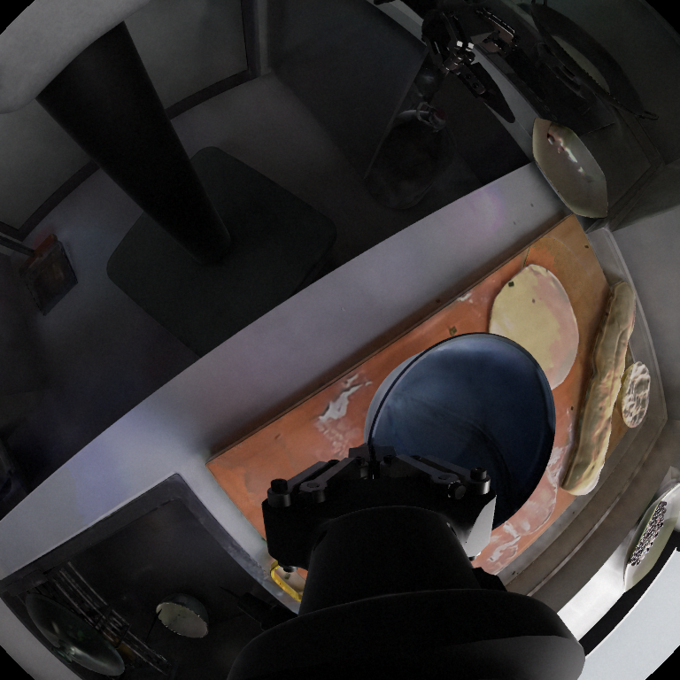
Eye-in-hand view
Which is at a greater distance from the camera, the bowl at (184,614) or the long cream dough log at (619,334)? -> The bowl.
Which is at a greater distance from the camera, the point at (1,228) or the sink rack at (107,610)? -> The point at (1,228).
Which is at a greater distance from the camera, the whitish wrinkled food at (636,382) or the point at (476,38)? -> The whitish wrinkled food at (636,382).
